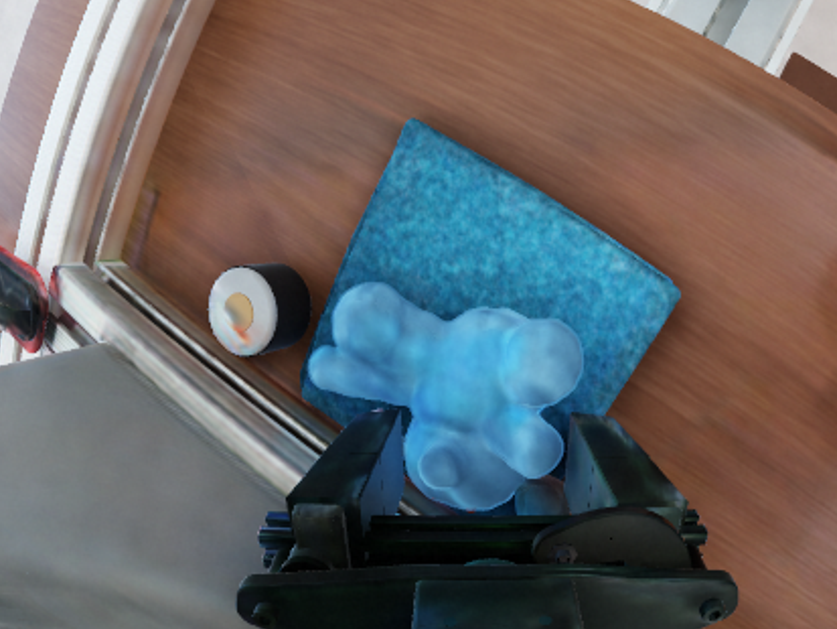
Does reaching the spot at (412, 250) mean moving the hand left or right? left
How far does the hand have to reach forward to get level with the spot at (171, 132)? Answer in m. ~0.100 m
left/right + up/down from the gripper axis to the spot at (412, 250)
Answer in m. left 0.022 m / up 0.046 m
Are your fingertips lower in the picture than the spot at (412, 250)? yes
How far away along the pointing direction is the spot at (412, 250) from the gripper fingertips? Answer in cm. ~4.3 cm
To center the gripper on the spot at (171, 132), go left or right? left
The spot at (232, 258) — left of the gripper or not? yes
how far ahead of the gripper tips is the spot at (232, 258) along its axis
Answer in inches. ~3.1 in
